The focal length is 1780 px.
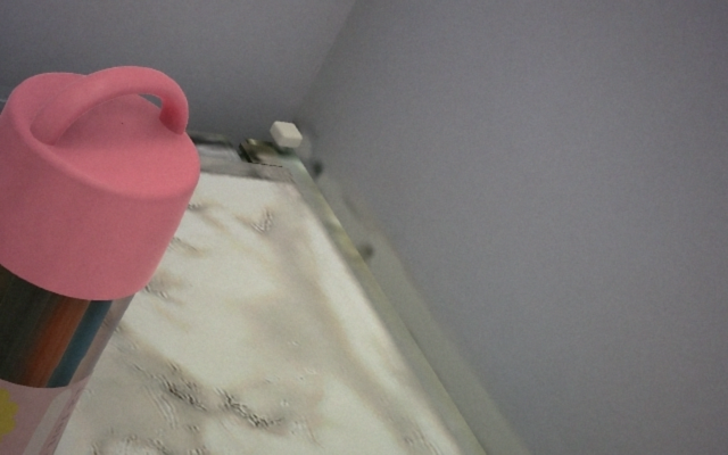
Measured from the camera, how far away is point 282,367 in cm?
54.8

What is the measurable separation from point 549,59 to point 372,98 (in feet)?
0.32

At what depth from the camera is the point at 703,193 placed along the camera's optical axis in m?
0.54

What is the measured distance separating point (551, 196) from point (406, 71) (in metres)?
0.10

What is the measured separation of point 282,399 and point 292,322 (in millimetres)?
42

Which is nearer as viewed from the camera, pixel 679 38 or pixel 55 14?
pixel 679 38

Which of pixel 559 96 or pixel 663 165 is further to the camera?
pixel 559 96

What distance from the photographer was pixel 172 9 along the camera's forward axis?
651 mm

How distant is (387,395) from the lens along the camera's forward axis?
0.56m

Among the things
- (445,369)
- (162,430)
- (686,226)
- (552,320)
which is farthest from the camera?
(445,369)

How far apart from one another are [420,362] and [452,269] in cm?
3.5

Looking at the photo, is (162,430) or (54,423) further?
(162,430)

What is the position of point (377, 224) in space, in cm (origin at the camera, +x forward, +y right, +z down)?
(66.3, 0.5, -0.1)

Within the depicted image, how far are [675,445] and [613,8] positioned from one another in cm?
14.3

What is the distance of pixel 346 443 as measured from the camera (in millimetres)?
533

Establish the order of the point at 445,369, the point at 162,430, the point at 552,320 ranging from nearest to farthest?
the point at 162,430, the point at 552,320, the point at 445,369

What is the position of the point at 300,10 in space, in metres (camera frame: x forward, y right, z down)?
(0.679, -0.024, -0.083)

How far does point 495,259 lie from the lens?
2.000 feet

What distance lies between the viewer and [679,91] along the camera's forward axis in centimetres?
55.1

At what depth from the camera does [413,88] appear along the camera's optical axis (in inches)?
25.78

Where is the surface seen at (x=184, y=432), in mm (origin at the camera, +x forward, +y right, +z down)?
(501, -50, 58)

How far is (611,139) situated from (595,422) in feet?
0.30

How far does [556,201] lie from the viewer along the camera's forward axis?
0.59 metres
